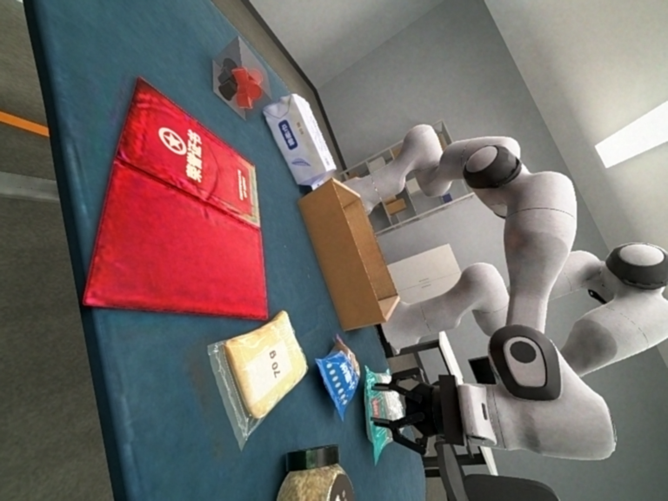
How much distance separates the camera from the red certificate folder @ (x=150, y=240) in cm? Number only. 27.1
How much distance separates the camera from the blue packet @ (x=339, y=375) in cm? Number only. 44.0
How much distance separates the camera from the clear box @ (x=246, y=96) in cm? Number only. 51.9
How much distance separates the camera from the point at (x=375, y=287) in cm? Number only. 83.6
